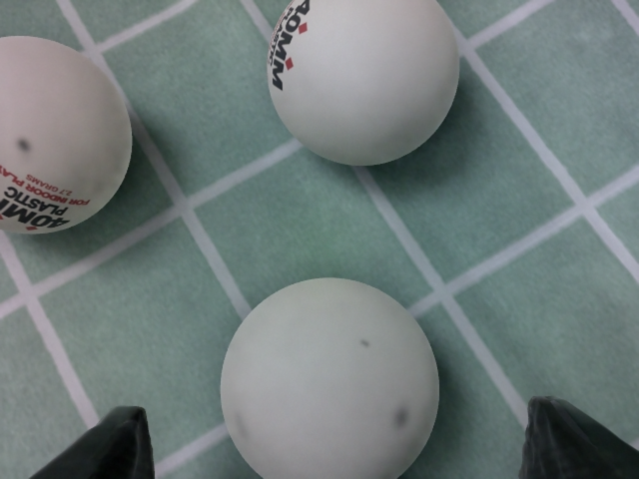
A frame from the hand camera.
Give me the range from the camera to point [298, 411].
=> 108 millimeters
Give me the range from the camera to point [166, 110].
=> 164 millimeters
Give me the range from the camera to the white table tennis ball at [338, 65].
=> 125 millimeters
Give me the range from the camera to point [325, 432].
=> 107 millimeters
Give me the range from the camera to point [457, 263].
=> 152 millimeters
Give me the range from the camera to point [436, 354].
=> 147 millimeters
